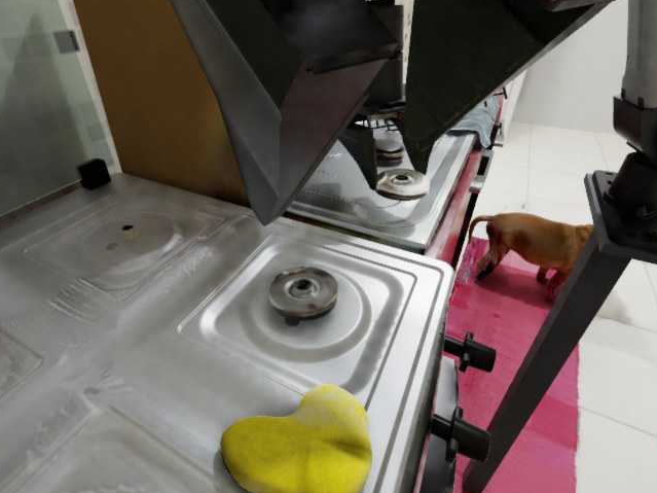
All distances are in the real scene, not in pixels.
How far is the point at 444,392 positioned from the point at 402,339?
137mm

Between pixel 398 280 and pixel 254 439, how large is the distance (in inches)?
8.70

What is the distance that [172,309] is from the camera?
1.139ft

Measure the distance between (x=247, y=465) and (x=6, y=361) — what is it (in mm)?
245

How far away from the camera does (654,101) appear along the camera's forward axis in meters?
0.414

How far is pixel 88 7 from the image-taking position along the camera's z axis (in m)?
0.437

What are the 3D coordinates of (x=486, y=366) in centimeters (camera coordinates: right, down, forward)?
(14.3, 11.1, 36.0)

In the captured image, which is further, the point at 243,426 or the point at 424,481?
the point at 424,481

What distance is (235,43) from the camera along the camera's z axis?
5.7 centimetres

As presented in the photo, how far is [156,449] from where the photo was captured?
245 millimetres

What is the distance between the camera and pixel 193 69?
0.423m

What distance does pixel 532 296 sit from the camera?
1.610 meters

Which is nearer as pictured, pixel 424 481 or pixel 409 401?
pixel 409 401

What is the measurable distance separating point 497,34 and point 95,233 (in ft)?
1.598

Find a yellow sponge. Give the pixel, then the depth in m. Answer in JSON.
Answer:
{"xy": [325, 433], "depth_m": 0.246}

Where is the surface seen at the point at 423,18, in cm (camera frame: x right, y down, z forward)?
(3.7, -9.4, 14.7)

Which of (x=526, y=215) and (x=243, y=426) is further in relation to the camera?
(x=526, y=215)

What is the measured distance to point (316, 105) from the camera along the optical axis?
0.063 meters

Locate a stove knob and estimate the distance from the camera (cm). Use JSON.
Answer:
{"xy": [454, 436], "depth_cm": 29.9}
